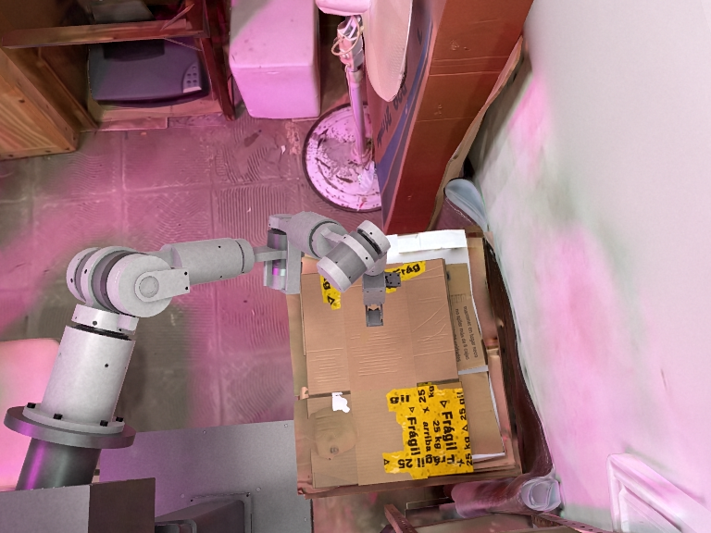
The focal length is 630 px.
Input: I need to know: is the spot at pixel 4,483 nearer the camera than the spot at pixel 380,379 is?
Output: no
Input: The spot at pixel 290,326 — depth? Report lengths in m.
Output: 1.56 m
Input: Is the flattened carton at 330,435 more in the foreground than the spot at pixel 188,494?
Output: yes
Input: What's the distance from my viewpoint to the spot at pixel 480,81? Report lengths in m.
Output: 1.48 m
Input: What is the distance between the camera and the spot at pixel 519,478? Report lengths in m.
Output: 1.45 m
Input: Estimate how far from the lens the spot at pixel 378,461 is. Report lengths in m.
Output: 1.43 m
